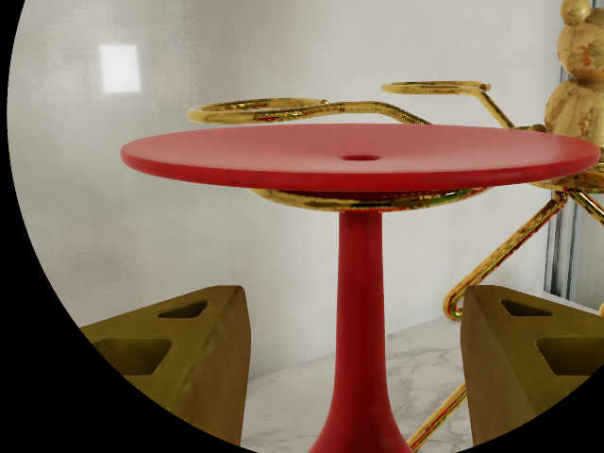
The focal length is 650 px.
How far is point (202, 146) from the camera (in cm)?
10.7
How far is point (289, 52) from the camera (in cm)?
59.0
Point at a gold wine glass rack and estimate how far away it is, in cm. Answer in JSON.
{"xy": [598, 56], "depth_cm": 18.7}
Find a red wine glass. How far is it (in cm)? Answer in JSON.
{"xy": [383, 157], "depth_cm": 11.0}
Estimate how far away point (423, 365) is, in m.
0.67
